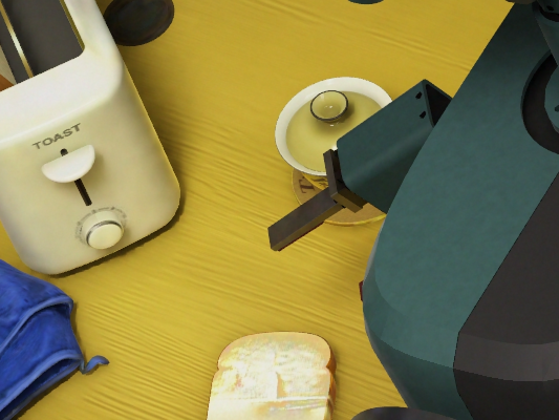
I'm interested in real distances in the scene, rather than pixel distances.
Question: Based on this photo, what's the distance between the spot at <162, 154> and the spot at <487, 68>? No need to be exact.
Answer: 2 feet.

Question: Need the farther of the spot at <318, 71> and the spot at <404, 365> from the camera.
Answer: The spot at <318, 71>.

Question: What is the true 3D distance from the spot at <318, 71> to the spot at <404, 365>? No need to be exact.
Answer: 3 feet.

Question: Which is at a greater distance from the camera, the spot at <347, 201> or the spot at <487, 68>?
Answer: The spot at <347, 201>.

Question: What's the z-distance of the spot at <162, 154> from the camera? No need to be exact.
Answer: 6 feet.

Question: What's the camera depth reading for the spot at <152, 195>? No need to be exact.
Answer: 6 feet.

Question: From where this photo was taken, how far away is the spot at <185, 181>? No need to be exact.
Answer: 6 feet.

